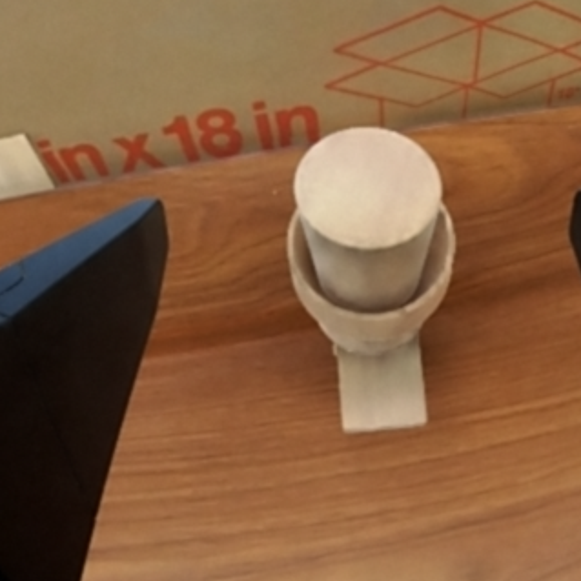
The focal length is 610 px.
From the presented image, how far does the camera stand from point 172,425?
27.5 cm

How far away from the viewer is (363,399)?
209 millimetres

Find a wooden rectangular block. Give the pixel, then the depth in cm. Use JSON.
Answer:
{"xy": [385, 394], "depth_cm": 20.8}

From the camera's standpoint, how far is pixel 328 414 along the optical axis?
0.268 metres

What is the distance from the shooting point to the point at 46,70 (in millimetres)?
275

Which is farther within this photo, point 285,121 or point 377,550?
point 285,121

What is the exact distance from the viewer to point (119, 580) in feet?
0.837

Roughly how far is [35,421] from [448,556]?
0.221 meters

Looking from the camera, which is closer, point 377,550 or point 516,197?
point 377,550

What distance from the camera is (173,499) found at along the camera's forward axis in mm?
264

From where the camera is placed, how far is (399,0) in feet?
0.845

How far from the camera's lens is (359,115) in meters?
0.318

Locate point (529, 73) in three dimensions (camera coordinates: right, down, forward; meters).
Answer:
(0.130, -0.116, 0.299)

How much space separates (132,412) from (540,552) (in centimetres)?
19.3

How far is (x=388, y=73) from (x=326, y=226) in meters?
0.203

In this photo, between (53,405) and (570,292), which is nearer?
(53,405)

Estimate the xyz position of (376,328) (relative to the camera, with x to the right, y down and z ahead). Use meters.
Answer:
(0.023, 0.011, 0.166)

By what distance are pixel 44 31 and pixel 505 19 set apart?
8.94 inches

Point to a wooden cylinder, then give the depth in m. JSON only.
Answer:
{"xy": [390, 219], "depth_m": 0.121}
